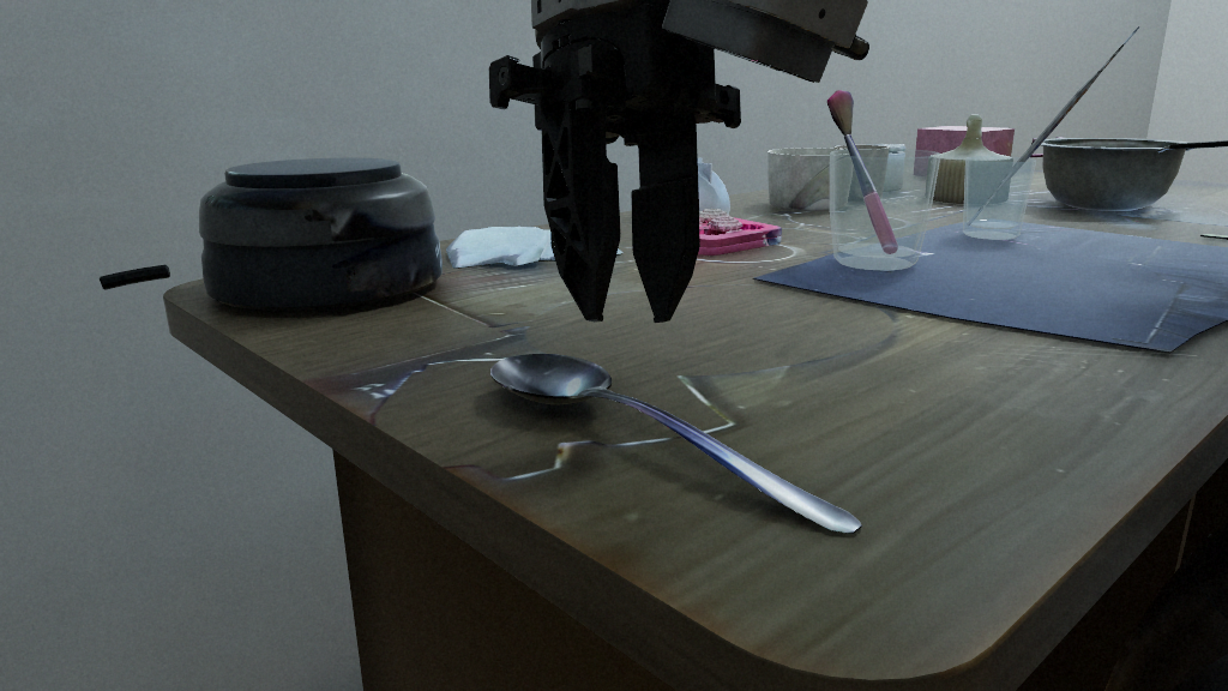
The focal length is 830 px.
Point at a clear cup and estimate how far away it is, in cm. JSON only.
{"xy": [890, 188], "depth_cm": 53.9}
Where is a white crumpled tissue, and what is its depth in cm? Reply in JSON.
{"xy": [529, 241], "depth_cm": 63.7}
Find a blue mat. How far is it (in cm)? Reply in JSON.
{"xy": [1168, 295], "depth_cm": 49.6}
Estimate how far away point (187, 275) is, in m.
0.848
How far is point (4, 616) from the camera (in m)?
0.803
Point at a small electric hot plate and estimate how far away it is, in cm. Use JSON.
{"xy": [336, 218], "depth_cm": 47.5}
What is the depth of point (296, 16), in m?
0.864
